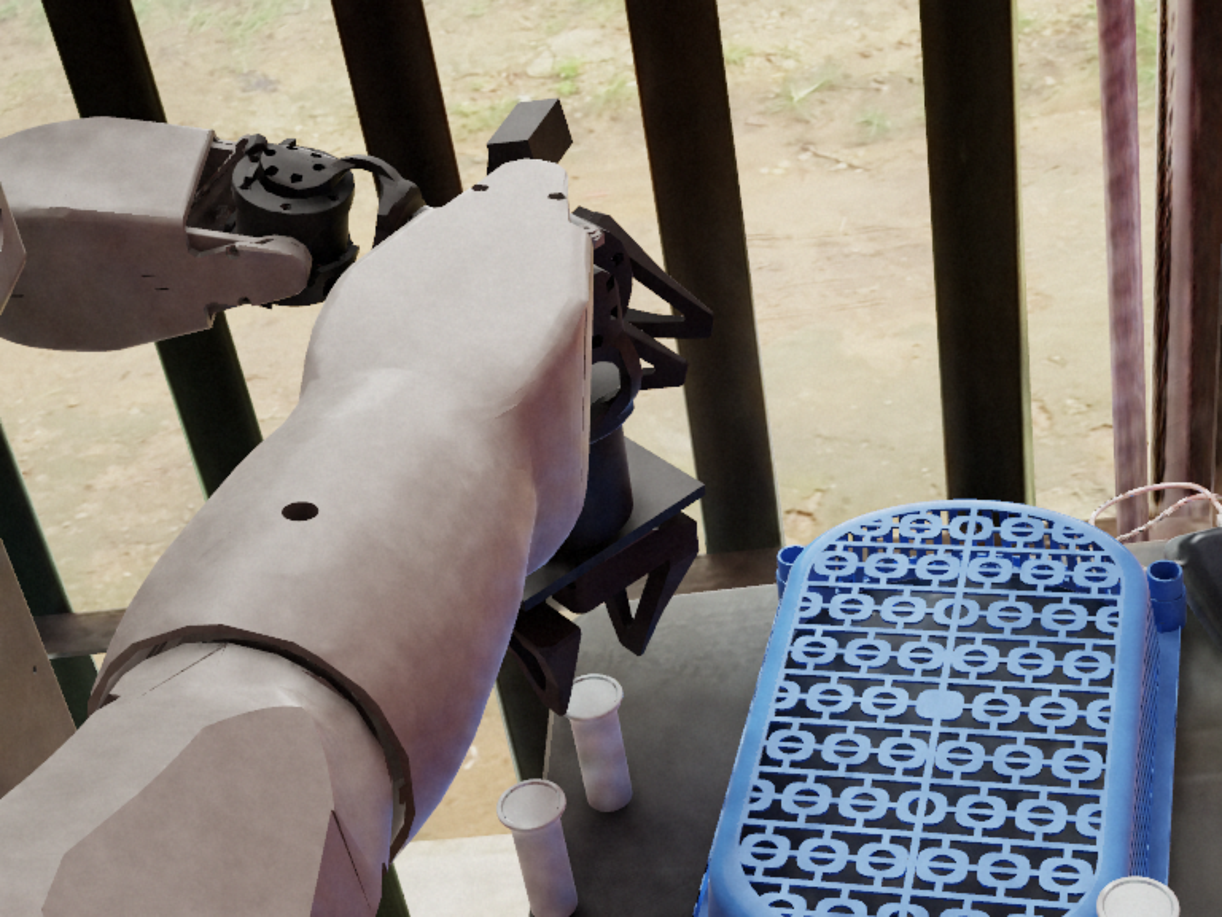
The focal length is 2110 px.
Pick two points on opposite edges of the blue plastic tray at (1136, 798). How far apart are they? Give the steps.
True size ≈ 21.3 cm
Opposite edges: (749, 708), (1177, 708)
Size in the image = 1177 - 749 = 428 px
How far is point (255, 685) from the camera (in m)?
0.532
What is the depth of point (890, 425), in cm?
294.6
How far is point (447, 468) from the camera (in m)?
0.635
